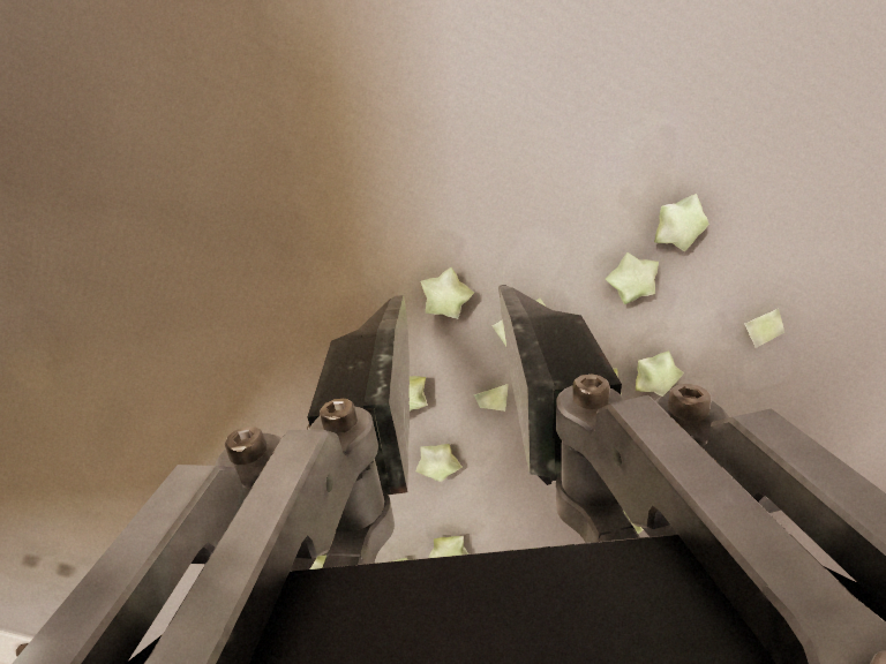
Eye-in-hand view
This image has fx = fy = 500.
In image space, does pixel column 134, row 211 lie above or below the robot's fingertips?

In the image, pixel column 134, row 211 is above the robot's fingertips.

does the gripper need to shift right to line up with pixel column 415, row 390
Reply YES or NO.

NO

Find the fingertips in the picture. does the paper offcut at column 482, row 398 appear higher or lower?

In the picture, the paper offcut at column 482, row 398 appears lower than the fingertips.

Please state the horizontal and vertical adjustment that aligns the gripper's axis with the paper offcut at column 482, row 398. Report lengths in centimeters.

You'd move 1.1 centimeters right and 4.0 centimeters down.

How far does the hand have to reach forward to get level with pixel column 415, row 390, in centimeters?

0.6 centimeters in the pointing direction.

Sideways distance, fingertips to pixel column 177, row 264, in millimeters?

82 millimeters left, more or less.

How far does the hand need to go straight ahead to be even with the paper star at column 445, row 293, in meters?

Roughly 0.008 meters ahead of the tips.

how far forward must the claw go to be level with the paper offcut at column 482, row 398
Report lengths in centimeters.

Something like 1.0 centimeters.

